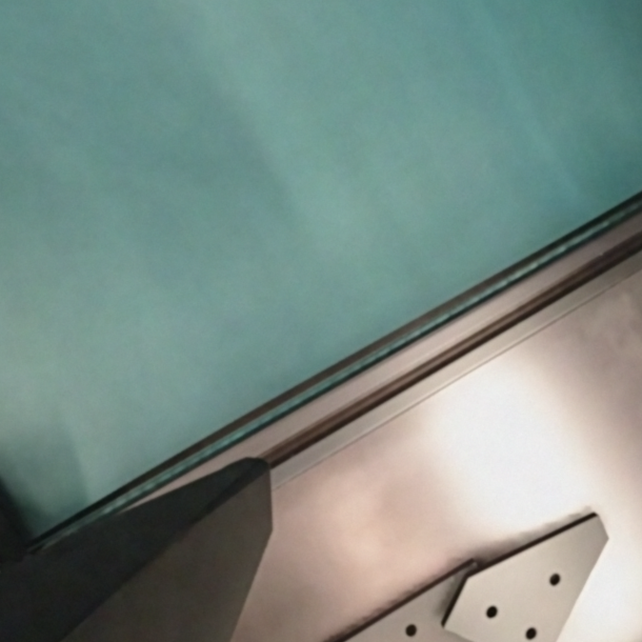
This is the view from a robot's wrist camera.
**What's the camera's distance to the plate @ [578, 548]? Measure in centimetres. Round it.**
20

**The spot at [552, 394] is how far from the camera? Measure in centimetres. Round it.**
20

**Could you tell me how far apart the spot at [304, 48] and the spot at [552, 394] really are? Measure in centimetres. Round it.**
16

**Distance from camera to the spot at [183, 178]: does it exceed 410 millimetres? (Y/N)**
N

